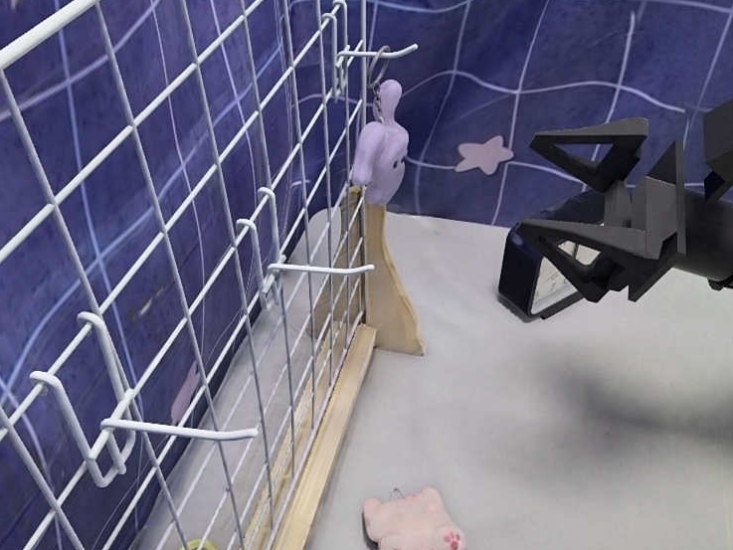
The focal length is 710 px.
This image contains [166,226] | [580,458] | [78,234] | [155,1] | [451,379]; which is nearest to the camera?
[166,226]

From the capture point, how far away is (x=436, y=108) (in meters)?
0.836

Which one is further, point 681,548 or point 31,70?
point 681,548

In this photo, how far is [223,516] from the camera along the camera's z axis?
2.026 feet

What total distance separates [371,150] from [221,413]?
345 mm

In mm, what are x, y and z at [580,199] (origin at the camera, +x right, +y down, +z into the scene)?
(238, -84, 786)

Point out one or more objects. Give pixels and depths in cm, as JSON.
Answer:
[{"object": "purple bunny plush keychain", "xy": [368, 170], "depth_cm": 48.6}, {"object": "white hook", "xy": [92, 465], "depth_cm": 27.0}, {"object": "white wire grid rack", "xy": [300, 469], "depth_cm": 60.7}, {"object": "pink plush keychain", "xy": [409, 521], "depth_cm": 57.8}]

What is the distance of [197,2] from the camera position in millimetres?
507

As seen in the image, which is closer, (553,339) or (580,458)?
(580,458)

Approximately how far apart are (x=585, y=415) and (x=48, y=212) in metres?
0.592

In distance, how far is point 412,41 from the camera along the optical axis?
0.764 meters

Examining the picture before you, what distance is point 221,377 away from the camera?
0.768 metres

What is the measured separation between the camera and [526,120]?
829mm

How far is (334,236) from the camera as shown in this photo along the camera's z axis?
0.912 metres

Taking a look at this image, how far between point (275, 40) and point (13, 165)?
1.163ft

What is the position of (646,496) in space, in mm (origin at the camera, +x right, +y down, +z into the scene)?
(250, 198, 630)

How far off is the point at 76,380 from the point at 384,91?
0.892ft

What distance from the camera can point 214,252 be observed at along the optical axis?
57.3 cm
